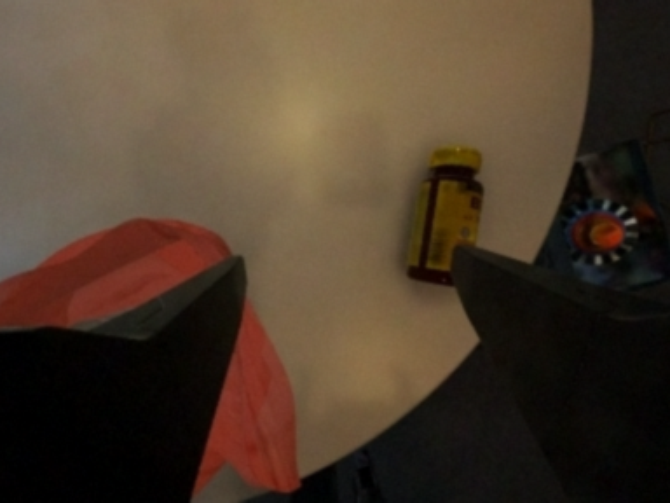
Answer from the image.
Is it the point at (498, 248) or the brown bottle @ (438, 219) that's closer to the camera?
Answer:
The brown bottle @ (438, 219), it seems.
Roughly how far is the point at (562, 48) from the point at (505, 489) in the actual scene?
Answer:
I get 1590 mm.
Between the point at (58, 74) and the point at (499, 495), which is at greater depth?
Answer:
The point at (499, 495) is more distant.
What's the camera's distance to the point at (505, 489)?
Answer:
Its depth is about 1405 mm.
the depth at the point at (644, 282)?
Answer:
That's 969 mm.
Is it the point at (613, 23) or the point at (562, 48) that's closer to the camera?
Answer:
The point at (562, 48) is nearer.
